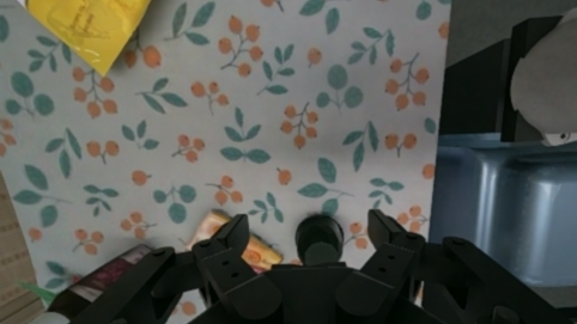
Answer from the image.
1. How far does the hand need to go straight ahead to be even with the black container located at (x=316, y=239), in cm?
12.5 centimeters
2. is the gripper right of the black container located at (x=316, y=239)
no
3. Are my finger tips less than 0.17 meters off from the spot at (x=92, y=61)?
no
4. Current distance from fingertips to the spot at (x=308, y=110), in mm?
219 millimeters
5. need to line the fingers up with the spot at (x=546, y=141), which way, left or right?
right
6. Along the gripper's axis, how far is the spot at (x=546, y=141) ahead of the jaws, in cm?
17.5 centimeters
